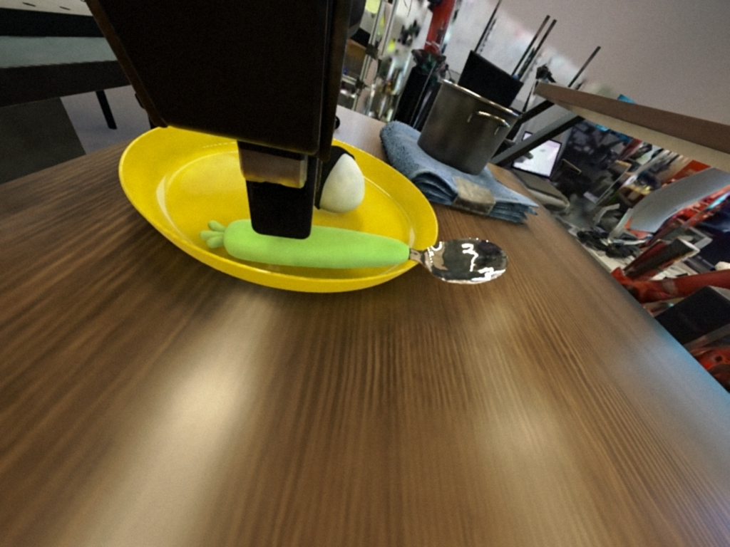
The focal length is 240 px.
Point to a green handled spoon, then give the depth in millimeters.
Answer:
(458,266), 137 millimeters

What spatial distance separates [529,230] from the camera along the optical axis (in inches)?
11.06

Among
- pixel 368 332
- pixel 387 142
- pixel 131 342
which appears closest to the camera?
pixel 131 342

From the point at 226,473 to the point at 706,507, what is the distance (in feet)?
0.64

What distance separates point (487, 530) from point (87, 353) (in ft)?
0.46

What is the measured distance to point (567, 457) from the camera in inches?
4.01

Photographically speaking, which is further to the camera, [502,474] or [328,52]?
[502,474]

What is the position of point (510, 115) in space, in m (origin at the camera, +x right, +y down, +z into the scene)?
(0.145, -0.157, 0.240)

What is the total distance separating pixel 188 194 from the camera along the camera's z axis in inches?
5.42

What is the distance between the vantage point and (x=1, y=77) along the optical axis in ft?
0.39

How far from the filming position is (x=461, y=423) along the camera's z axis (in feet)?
0.32

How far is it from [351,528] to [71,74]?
0.895 ft

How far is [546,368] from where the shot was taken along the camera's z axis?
0.13 m

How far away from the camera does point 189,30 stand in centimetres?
3.1

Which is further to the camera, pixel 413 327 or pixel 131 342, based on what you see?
pixel 413 327

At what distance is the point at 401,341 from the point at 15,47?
0.27m

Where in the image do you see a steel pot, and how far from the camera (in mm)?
(458, 142), 256 mm

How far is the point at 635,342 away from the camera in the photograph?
0.18 m

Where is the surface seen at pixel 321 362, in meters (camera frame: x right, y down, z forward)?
(-0.018, 0.036, 0.098)

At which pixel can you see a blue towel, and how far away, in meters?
[436, 183], 0.238 meters
